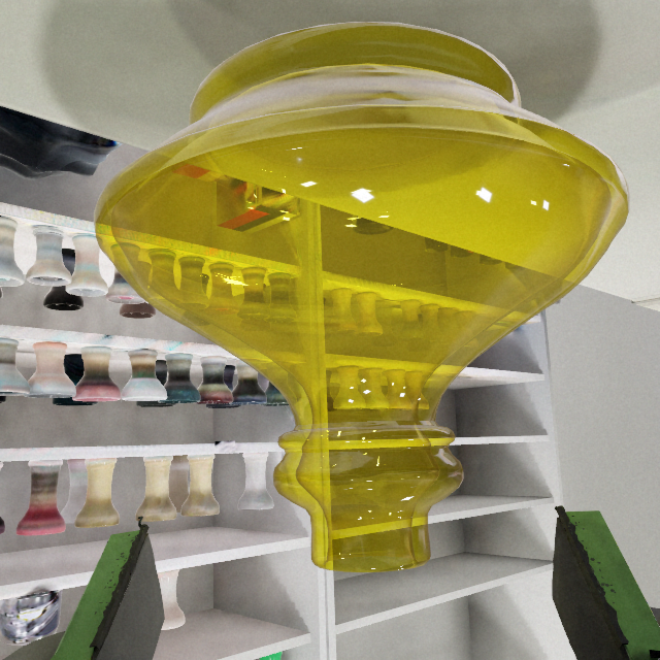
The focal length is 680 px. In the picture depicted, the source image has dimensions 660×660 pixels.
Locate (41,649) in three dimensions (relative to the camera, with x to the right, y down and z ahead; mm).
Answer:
(-50, 55, 117)

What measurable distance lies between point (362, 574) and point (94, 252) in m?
1.017

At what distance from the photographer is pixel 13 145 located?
101.4 centimetres

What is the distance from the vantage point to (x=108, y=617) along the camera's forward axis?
118mm

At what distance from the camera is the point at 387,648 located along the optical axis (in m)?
1.615

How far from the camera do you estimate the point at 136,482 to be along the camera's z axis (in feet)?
4.060

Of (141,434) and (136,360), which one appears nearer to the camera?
(136,360)

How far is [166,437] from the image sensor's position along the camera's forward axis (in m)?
1.293

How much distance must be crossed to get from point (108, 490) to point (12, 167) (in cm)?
53.1

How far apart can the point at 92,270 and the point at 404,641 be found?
1220 mm

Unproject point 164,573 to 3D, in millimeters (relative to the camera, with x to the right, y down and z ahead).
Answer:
(-234, 345, 960)

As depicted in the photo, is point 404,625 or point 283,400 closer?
point 283,400

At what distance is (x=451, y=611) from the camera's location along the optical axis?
70.78 inches

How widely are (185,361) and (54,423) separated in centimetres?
30.1

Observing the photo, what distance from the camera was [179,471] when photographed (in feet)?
3.685

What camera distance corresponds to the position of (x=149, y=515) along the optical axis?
38.41 inches

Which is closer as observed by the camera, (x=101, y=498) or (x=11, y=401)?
(x=101, y=498)
